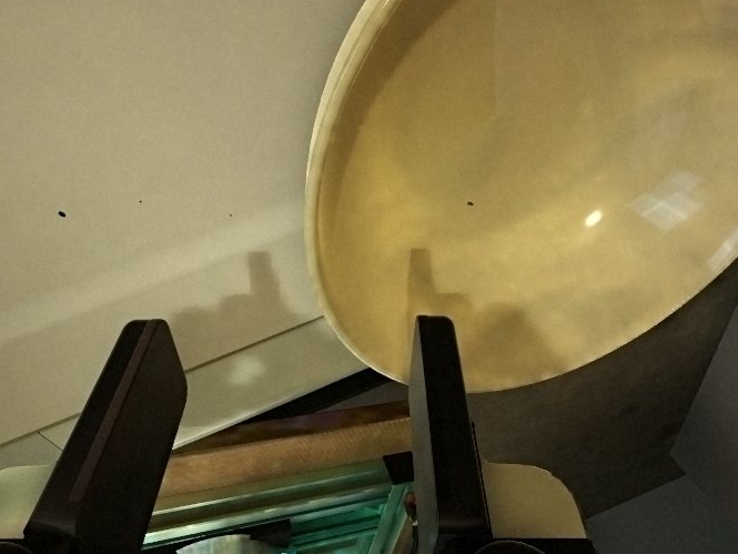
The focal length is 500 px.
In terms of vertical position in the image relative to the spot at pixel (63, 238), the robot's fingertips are further down.
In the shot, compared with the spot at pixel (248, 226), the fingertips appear lower.
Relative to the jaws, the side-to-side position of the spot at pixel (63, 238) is 0.07 metres to the left.
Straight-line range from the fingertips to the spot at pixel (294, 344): 0.10 metres.
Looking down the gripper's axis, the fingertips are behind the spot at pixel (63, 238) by 0.05 metres.
